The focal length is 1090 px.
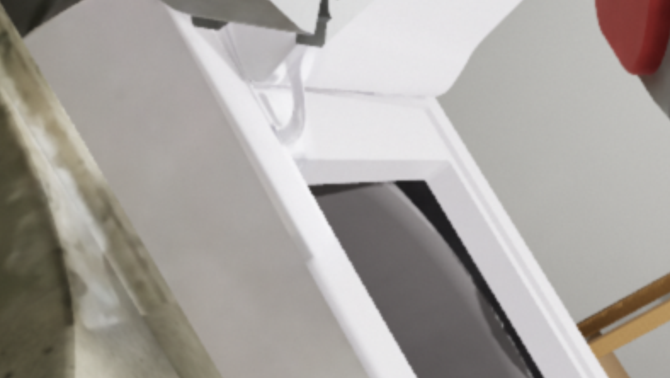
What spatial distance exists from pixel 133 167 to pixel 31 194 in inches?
8.72

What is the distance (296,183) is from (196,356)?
22.7 cm

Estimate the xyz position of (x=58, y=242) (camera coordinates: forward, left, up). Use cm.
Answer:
(59.2, 15.2, -2.9)

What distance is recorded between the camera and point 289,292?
0.778 metres

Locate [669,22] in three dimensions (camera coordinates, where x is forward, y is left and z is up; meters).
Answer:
(0.116, -0.035, 0.017)

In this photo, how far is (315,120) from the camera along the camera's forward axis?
0.959 metres

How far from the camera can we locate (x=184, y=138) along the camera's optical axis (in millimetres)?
809

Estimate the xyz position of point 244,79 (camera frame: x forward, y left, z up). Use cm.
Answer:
(84.4, 7.1, 8.5)

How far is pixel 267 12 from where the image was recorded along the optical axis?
24.6 cm

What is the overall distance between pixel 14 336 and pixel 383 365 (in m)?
0.285

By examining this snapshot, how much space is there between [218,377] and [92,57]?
0.321 meters

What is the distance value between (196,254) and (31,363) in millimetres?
258

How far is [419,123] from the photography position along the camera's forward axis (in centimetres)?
125.1

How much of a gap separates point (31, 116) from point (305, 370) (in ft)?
0.895

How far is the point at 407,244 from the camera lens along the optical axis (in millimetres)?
1248

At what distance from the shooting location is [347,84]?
0.991m

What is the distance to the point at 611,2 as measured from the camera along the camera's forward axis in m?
0.133

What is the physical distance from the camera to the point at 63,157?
24.72 inches
